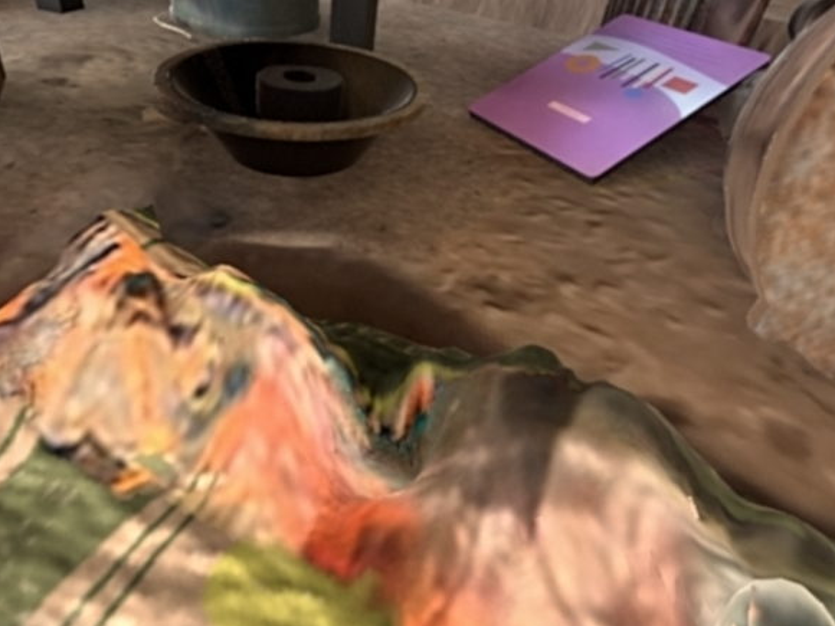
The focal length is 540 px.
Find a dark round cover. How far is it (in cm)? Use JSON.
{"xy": [285, 92], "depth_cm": 46.6}
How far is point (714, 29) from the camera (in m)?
0.574
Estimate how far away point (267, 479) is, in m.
0.211
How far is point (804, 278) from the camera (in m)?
0.284
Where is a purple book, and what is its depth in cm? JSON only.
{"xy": [595, 115], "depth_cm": 51.3}
